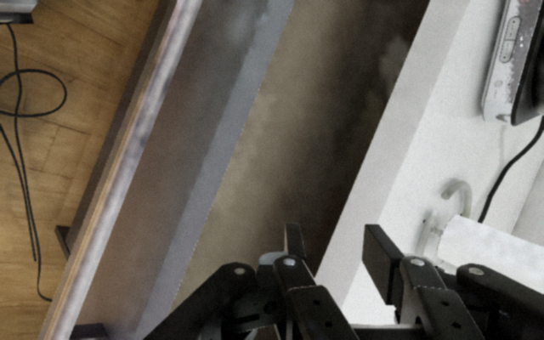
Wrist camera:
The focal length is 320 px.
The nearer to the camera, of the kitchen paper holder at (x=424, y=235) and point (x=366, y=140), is the kitchen paper holder at (x=424, y=235).
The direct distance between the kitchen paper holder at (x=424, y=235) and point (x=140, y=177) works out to 11.5 inches.
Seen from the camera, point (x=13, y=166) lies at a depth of 33.4 inches.
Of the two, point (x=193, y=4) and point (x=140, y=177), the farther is point (x=140, y=177).
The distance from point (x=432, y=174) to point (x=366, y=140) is 7.8 inches.
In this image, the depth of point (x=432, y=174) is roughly 13.2 inches.
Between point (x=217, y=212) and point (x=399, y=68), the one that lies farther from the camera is point (x=399, y=68).
